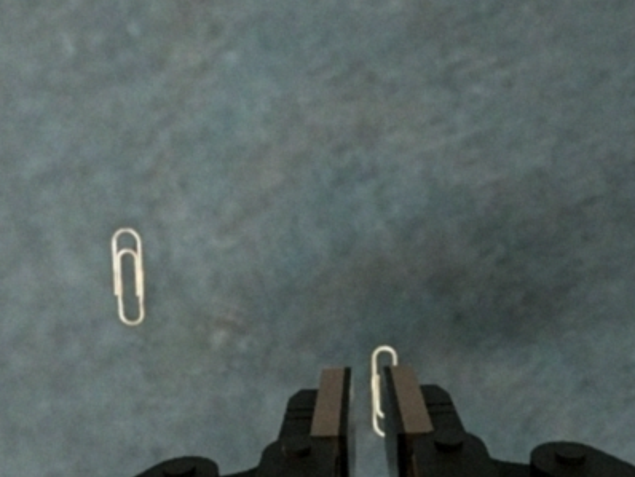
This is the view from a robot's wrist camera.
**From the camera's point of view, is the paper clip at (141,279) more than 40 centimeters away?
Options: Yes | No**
No

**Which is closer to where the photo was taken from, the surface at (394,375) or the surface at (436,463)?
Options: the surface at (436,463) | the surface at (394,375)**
the surface at (436,463)

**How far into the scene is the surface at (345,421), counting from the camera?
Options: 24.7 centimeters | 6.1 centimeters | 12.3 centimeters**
12.3 centimeters

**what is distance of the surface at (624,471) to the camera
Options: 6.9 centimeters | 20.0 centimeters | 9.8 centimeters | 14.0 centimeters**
9.8 centimeters

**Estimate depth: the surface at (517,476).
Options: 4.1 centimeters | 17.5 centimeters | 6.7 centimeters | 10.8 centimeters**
10.8 centimeters

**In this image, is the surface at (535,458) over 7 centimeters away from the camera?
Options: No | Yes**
Yes

